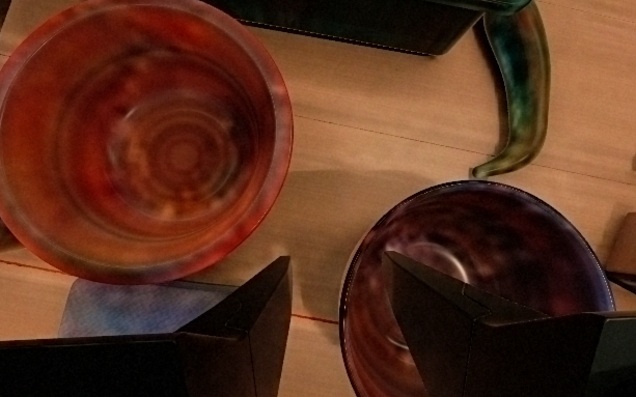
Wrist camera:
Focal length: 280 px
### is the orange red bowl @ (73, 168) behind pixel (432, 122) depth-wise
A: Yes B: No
B

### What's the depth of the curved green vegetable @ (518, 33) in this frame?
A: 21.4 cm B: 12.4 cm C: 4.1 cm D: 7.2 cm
A

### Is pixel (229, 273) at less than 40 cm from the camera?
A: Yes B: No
A

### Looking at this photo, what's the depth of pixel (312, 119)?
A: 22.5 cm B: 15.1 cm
A

